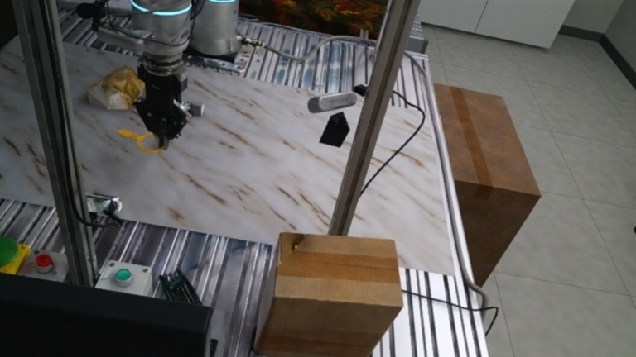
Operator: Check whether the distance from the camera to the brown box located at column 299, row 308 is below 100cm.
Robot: yes
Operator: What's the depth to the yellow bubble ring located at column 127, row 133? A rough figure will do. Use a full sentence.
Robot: The depth of the yellow bubble ring located at column 127, row 133 is 111cm.
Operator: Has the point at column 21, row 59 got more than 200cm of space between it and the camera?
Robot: no
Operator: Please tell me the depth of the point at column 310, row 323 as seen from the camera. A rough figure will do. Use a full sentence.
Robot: Relative to the camera, the point at column 310, row 323 sits at a depth of 76cm.
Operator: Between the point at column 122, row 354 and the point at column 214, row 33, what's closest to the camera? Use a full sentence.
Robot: Comparing how far the point at column 122, row 354 and the point at column 214, row 33 are from the camera, the nearer is the point at column 122, row 354.
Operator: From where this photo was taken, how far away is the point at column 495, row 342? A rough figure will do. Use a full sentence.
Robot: In this image, the depth of the point at column 495, row 342 is roughly 186cm.
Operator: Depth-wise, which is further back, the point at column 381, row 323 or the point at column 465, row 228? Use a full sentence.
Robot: Checking the point at column 381, row 323 against the point at column 465, row 228, the farther from the camera turns out to be the point at column 465, row 228.
